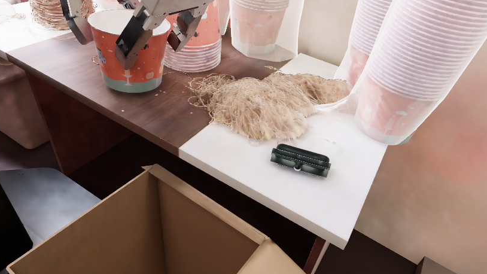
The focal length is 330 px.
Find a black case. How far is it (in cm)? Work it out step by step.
Pixel: (297, 159)
Edges: (271, 151), (329, 168)
Span in the image = √((329 − 271)² + (168 − 151)²) = 60 px
Real span ≈ 11.1 cm
Depth = focal length × real span ÷ span in the image = 330 × 11.1 ÷ 60 = 61.0 cm
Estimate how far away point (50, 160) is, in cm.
139.0
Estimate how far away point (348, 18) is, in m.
0.92
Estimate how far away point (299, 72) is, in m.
0.93
